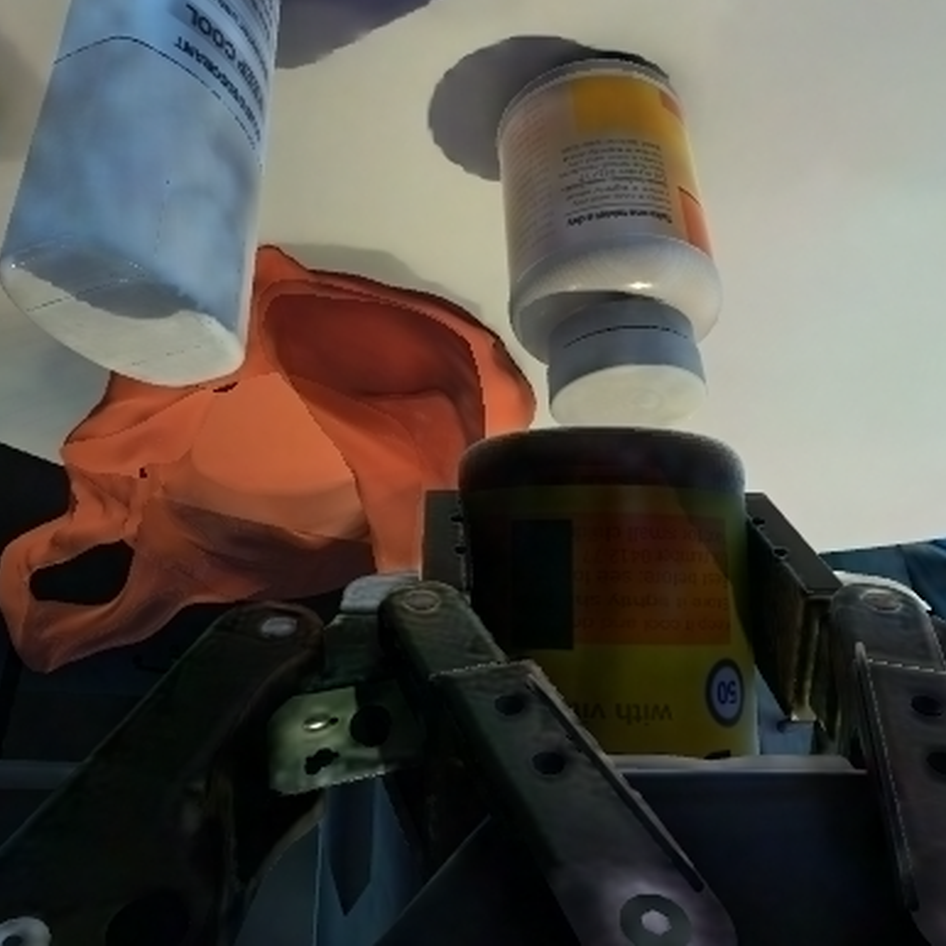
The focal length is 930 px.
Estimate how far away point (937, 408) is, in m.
0.456
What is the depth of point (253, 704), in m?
0.102
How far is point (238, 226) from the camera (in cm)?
17.1
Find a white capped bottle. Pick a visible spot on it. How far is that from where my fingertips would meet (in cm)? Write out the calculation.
Where the fingertips would meet: pixel (589, 536), depth ≈ 17.1 cm
White capped bottle: pixel (567, 214), depth ≈ 23.4 cm
Forward = object depth − fingertip depth = 23.4 − 17.1 = 6.3 cm
Right of the fingertips ≈ 0.3 cm
Down from the fingertips ≈ -6.9 cm
Straight-line distance = √(forward² + right² + down²) = √(6.3² + 0.3² + (-6.9)²) = 9.3 cm
